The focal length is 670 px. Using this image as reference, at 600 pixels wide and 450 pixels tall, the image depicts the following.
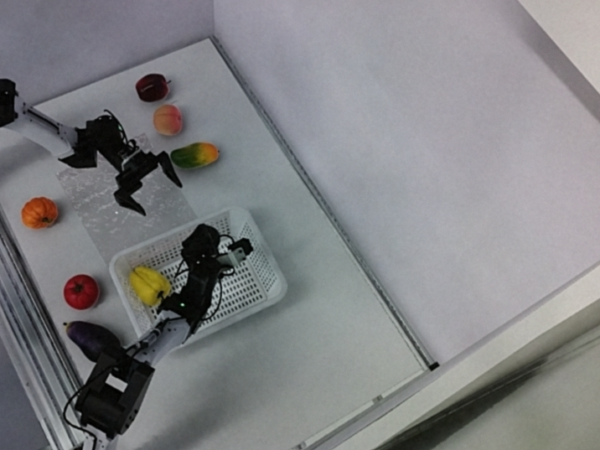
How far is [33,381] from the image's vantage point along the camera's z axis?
58.78 inches

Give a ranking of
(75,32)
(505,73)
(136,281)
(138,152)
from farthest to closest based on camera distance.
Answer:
(75,32) > (136,281) > (138,152) > (505,73)

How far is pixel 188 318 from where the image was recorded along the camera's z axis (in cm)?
129.4

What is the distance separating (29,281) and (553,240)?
121.6cm

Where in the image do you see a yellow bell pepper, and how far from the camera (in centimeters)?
(148, 284), 154.0 centimeters

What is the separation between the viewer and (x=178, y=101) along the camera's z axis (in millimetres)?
1837

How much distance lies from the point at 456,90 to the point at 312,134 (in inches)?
25.22

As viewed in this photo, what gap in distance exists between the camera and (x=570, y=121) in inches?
33.34

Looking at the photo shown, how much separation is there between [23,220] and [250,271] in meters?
0.552

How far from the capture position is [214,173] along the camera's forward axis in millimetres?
1758

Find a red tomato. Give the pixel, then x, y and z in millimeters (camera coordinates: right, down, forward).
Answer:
[79,293], at (-504, 157, 1532)

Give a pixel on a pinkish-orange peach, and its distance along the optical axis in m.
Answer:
(162, 117), 1.726 m

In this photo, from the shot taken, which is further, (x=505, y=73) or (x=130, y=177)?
(x=130, y=177)

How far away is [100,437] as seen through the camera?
115.4cm

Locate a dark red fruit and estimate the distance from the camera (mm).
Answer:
[148,90], 1769 mm

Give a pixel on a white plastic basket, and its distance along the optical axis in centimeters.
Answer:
(117, 268), 153.5 centimeters

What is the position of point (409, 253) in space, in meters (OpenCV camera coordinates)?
(0.240, 0.062, 1.462)

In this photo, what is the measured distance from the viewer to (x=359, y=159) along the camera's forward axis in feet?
4.801

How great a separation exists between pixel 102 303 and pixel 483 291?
884 mm

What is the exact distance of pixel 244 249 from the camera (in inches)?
57.05

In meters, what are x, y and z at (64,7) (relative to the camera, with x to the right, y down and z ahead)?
(-0.553, -0.509, 1.578)

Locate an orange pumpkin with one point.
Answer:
(38,210)

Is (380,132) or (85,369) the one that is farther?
(85,369)
